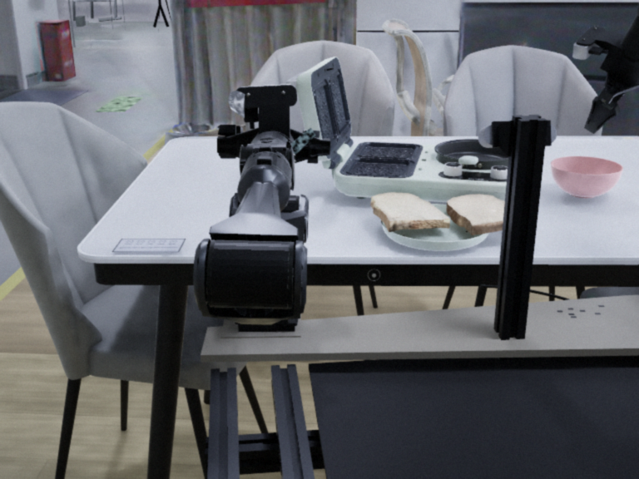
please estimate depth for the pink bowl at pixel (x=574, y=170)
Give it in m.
~1.49 m
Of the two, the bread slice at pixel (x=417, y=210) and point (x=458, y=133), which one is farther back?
point (x=458, y=133)
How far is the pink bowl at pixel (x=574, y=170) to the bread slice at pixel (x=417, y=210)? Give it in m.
~0.42 m
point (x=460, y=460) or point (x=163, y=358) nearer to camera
point (x=460, y=460)
